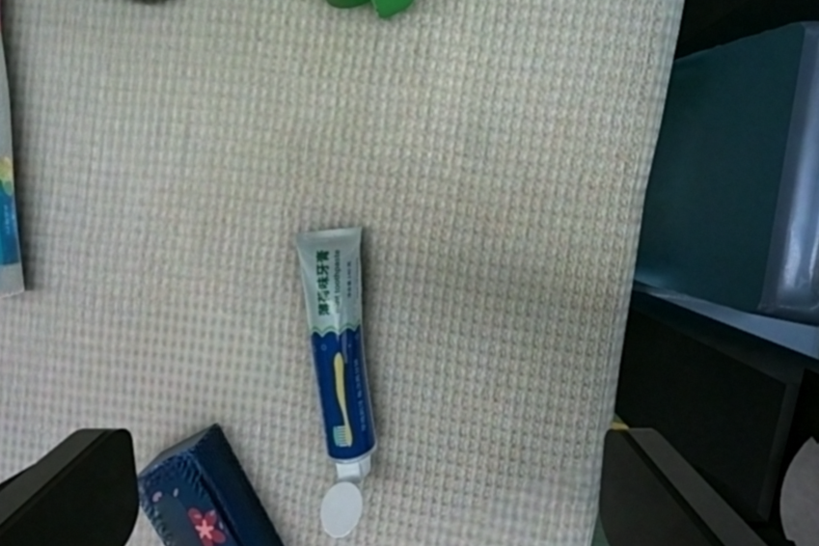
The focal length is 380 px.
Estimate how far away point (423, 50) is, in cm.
30.0
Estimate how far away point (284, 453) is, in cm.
31.8
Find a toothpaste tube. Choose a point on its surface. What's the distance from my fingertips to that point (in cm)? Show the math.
Where the fingertips would meet: at (371, 448), depth ≈ 7.6 cm
Toothpaste tube: at (339, 255), depth ≈ 28.9 cm
Ahead = object depth - fingertip depth = 28.9 - 7.6 = 21.3 cm
Right of the fingertips ≈ -4.1 cm
Down from the fingertips ≈ -2.0 cm
Distance = sqrt(ahead^2 + right^2 + down^2) = sqrt(21.3^2 + (-4.1)^2 + (-2.0)^2) = 21.8 cm
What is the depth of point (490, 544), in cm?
30.9
